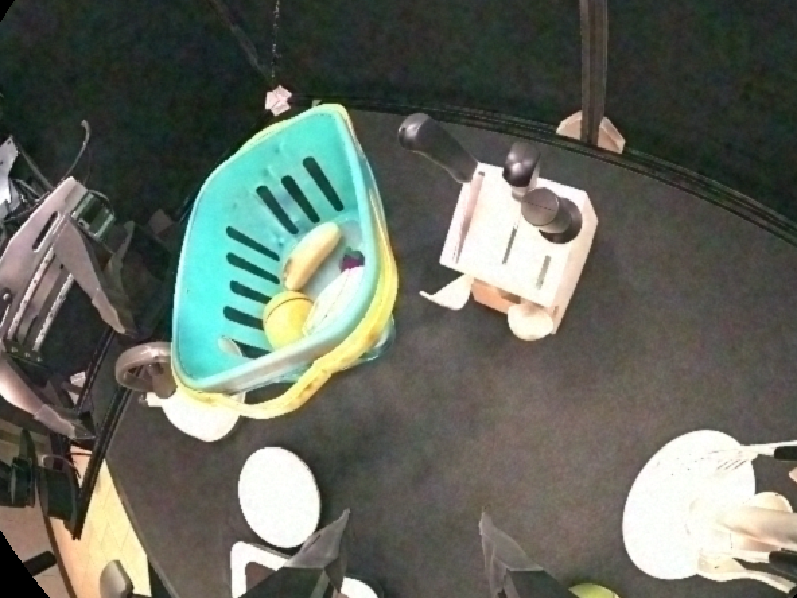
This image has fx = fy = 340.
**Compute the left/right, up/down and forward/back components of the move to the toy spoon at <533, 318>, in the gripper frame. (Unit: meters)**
0.071 m to the right, 0.014 m up and 0.118 m forward.

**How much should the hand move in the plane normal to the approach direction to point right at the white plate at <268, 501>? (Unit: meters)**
0.142 m to the left and 0.179 m down.

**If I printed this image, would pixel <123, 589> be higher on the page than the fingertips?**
No.

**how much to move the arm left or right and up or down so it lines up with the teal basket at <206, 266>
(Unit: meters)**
0.196 m to the left and 0.025 m up.

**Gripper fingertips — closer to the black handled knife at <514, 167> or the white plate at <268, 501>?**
The black handled knife.

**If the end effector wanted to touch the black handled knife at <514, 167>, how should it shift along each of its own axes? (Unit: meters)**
0.036 m to the right, 0.102 m up and 0.059 m forward.

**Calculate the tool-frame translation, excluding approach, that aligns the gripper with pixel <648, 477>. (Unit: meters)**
0.167 m to the right and 0.094 m down.

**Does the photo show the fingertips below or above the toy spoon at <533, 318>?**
Below.

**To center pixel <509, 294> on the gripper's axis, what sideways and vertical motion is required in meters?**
0.073 m to the right and 0.005 m up.

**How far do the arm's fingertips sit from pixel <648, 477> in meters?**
Roughly 0.201 m.

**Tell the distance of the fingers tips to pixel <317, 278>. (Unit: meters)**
Roughly 0.295 m.

